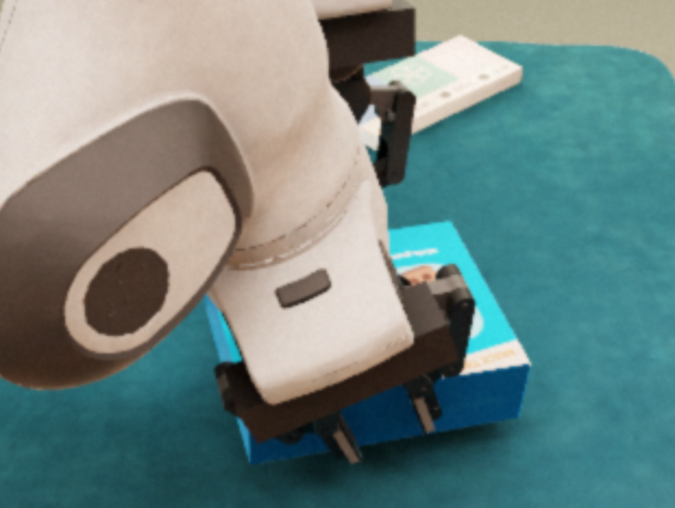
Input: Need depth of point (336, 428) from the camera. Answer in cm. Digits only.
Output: 55.8
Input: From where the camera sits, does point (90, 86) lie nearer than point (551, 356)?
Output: yes
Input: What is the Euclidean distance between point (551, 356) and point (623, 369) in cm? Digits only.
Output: 4.5
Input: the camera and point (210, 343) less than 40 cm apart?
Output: no
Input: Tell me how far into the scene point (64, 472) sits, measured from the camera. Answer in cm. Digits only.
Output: 62.1
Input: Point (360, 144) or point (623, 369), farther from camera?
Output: point (623, 369)
